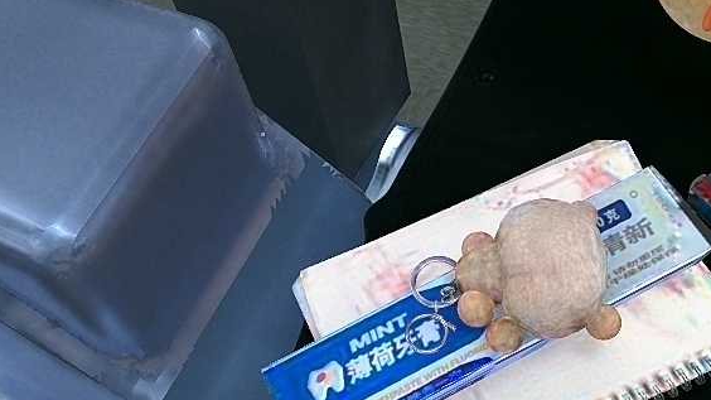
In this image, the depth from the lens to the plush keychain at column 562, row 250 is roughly 43.7 cm.
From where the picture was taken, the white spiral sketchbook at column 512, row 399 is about 49.5 cm away.
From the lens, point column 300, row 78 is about 84.7 cm away.
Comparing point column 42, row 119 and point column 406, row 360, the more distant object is point column 42, row 119.
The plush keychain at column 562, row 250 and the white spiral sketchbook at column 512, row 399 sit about 10.0 cm from each other.
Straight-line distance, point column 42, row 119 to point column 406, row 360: 29.7 cm.
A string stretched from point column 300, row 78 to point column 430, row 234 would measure 33.2 cm.
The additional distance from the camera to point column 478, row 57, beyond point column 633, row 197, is 12.7 cm.
